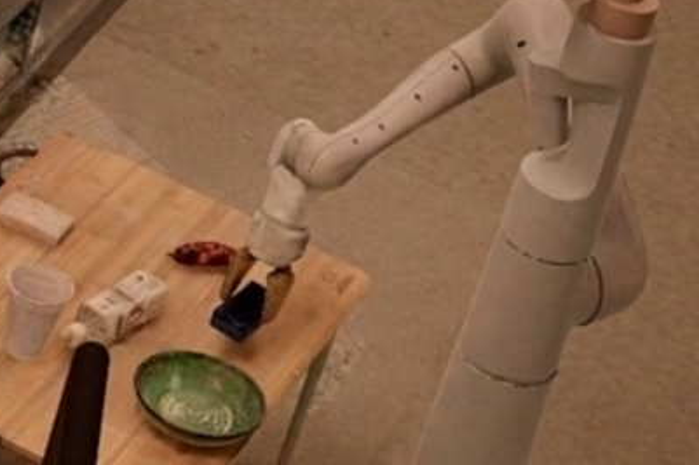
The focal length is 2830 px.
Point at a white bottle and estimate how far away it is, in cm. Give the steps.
Position in the image: (101, 312)
Opposite edges: (110, 287), (133, 327)
Span in the image = √((133 - 110)² + (327 - 287)²) = 46 px
Actual span ≈ 7.2 cm
Depth = focal length × actual span / span in the image = 2830 × 7.2 / 46 = 443.0 cm
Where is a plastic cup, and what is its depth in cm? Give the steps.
Position in the image: (46, 293)
Opposite edges: (38, 356), (41, 263)
Span in the image = √((41 - 38)² + (356 - 263)²) = 93 px
Actual span ≈ 14.2 cm
Depth = focal length × actual span / span in the image = 2830 × 14.2 / 93 = 432.1 cm
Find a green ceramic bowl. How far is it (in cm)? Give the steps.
Position in the image: (190, 390)
Opposite edges: (137, 367), (255, 426)
Span in the image = √((255 - 137)² + (426 - 367)²) = 132 px
Actual span ≈ 19.9 cm
Depth = focal length × actual span / span in the image = 2830 × 19.9 / 132 = 426.6 cm
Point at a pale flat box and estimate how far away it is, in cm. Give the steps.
Position in the image: (23, 209)
Opposite edges: (0, 203), (67, 234)
Span in the image = √((67 - 0)² + (234 - 203)²) = 74 px
Actual span ≈ 12.0 cm
Depth = focal length × actual span / span in the image = 2830 × 12.0 / 74 = 458.9 cm
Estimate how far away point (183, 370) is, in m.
4.319
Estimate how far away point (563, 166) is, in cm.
398.4
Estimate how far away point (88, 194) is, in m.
4.689
